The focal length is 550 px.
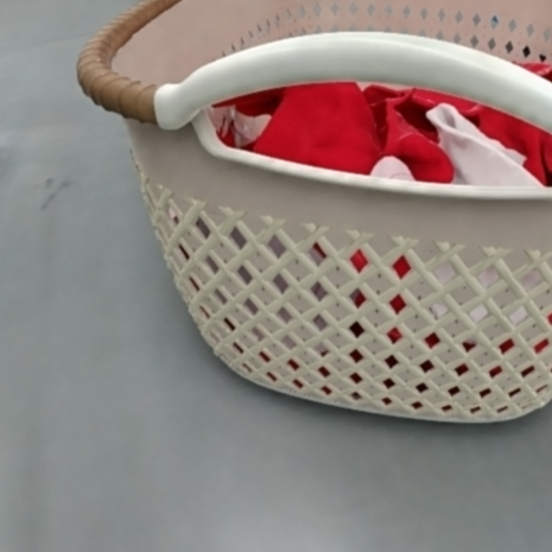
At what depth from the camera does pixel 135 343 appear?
0.911 feet

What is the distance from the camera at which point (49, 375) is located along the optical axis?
0.867 ft

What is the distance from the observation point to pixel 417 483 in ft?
0.690

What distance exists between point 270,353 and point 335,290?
0.054 metres

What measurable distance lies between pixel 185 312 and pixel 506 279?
0.186 meters

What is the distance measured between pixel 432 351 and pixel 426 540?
7.9cm

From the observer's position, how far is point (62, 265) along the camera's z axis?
12.91 inches

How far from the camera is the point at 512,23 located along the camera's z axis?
0.501 m

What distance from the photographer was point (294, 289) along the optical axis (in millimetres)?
173

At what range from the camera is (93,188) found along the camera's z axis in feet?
1.282

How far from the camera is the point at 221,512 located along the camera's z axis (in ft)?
0.683

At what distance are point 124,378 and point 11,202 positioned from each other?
8.15 inches

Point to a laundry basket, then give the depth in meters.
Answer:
[159,77], 0.220 meters

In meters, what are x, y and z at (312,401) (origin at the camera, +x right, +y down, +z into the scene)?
(0.016, 0.057, 0.245)

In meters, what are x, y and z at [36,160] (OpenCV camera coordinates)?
(-0.205, -0.095, 0.431)
